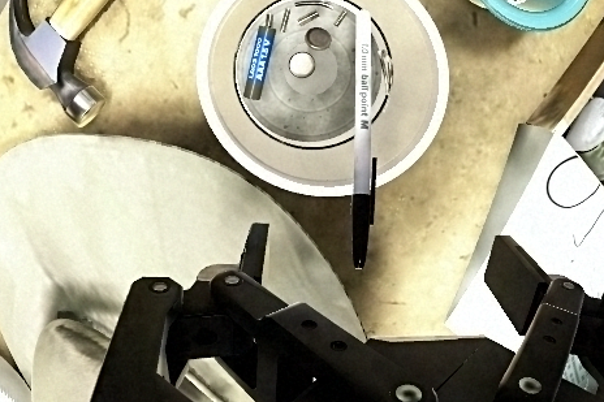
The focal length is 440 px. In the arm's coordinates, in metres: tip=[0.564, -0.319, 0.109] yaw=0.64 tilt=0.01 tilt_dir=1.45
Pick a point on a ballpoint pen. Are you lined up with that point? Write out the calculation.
Ballpoint pen: pixel (365, 182)
Spot straight below the gripper: (365, 203)
Error right in the image ≈ 0.000 m
Error up in the image ≈ 0.009 m
Image right, in the arm's axes = (cos(yaw), sin(yaw)) = (cos(0.64), sin(0.64)) = (0.802, 0.597)
Image up, in the arm's axes = (-sin(yaw), cos(yaw)) = (-0.597, 0.802)
Move = error right × image right + error up × image up = 0.000 × (0.802, 0.597) + 0.009 × (-0.597, 0.802) = (-0.005, 0.007) m
Target = tip + move = (0.564, -0.319) + (-0.005, 0.007) = (0.559, -0.312) m
Distance to move = √((-0.005)² + 0.007²) = 0.009 m
Lined up (within 0.02 m)? 0.009 < 0.02, so yes
